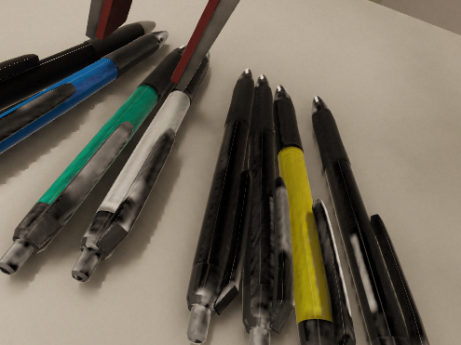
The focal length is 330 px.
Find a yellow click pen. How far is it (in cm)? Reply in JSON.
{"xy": [316, 275], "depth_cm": 9.5}
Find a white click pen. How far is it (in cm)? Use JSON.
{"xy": [118, 203], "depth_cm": 9.5}
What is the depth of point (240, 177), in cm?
11.4
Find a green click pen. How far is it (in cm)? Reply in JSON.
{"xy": [44, 215], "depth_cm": 8.3}
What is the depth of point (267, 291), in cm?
8.8
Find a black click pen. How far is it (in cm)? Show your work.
Pixel: (231, 183)
Endpoints: (206, 203), (250, 211)
Apparent span = √((250 − 206)² + (211 − 203)²) = 45 px
True span ≈ 1.4 cm
Distance from the camera = focal length × true span ÷ apparent span = 330 × 1.4 ÷ 45 = 10.3 cm
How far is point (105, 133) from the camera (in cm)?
11.2
